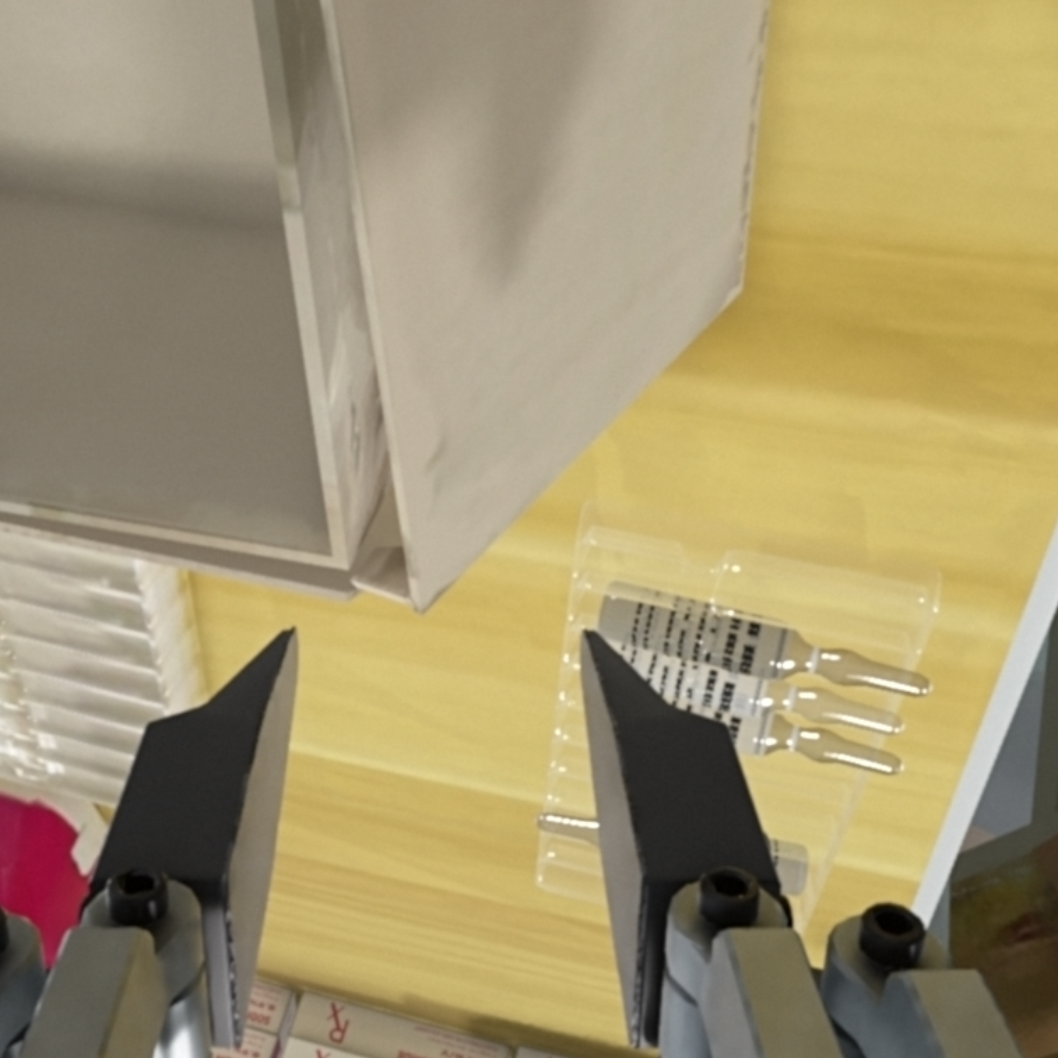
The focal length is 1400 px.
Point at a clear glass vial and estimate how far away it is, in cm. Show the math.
Location: (706, 638)
Edge pixels: (598, 615), (930, 687)
Apparent size = sqrt((930 - 598)^2 + (687 - 615)^2) = 340 px
Real size ≈ 9.3 cm
Distance = focal length * real size / apparent size = 1400 * 9.3 / 340 = 38.3 cm
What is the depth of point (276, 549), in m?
0.27
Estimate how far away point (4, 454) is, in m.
0.29
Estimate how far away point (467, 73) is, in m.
0.20
